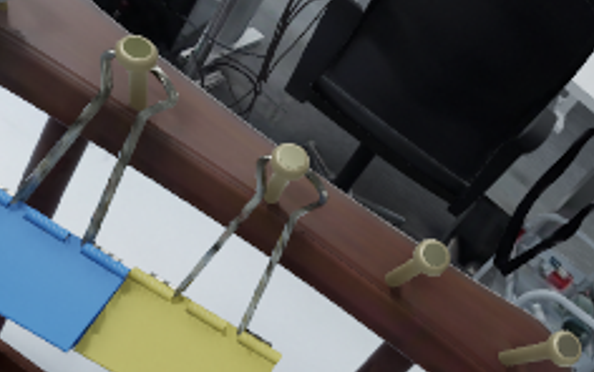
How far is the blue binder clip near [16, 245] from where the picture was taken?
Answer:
20.3 cm.
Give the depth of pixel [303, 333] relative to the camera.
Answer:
44.2 cm.
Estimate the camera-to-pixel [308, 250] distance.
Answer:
20.8 cm.
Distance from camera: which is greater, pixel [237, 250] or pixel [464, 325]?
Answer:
Pixel [237, 250].
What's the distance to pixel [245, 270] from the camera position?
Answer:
46.1 cm.
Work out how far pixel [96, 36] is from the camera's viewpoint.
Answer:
22.8 cm.
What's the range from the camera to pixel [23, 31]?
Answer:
21.0 cm.
